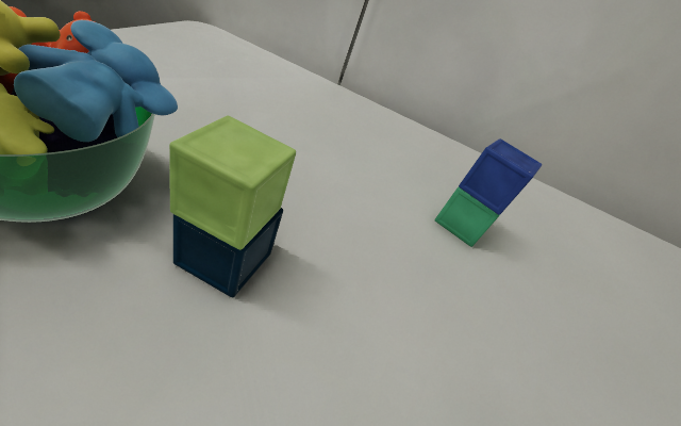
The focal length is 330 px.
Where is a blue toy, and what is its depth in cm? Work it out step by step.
Pixel: (113, 80)
Edge pixels: (30, 110), (147, 56)
Span in pixels = sqrt((147 - 30)^2 + (110 - 56)^2) = 129 px
Real span: about 8.0 cm
Depth = focal length * real span / span in pixels = 330 * 8.0 / 129 = 20.5 cm
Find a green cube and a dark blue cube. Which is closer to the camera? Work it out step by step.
Green cube: pixel (470, 214), depth: about 37.5 cm
Dark blue cube: pixel (232, 274), depth: about 22.4 cm
Depths: 22.4 < 37.5
Answer: dark blue cube
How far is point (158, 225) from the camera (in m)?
0.27
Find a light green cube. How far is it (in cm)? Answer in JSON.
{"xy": [209, 190], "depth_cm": 18.7}
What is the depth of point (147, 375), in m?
0.19
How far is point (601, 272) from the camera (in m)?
0.45
